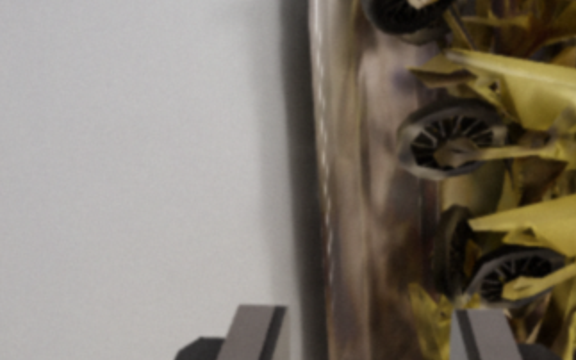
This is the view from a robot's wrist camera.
Could you estimate how far point <15, 357> is from the camera? Measure in centimetres. Tell me briefly.

34.8 centimeters from the camera.

Could you estimate how far point <500, 102> is from the camera? Measure in centimetres. Tell me briefly.

35.8 centimeters from the camera.

Could you estimate how far point <27, 355> is from the camera? Measure in centimetres. Tell me briefly.

35.0 centimeters from the camera.

Could you estimate how far point <186, 286> is from the camera? Measure in centimetres. Tell me briefly.

37.8 centimeters from the camera.

Could you estimate how far point <207, 32> is from the camera? Measure in centimetres. Tell me briefly.

36.6 centimeters from the camera.

Could you estimate how far point <141, 319> is from the camera? Measure in centimetres. Tell me briefly.

37.0 centimeters from the camera.

What's the depth to point <275, 79>? Measure in centimetres. Tell me briefly.

Depth: 38.3 centimeters.

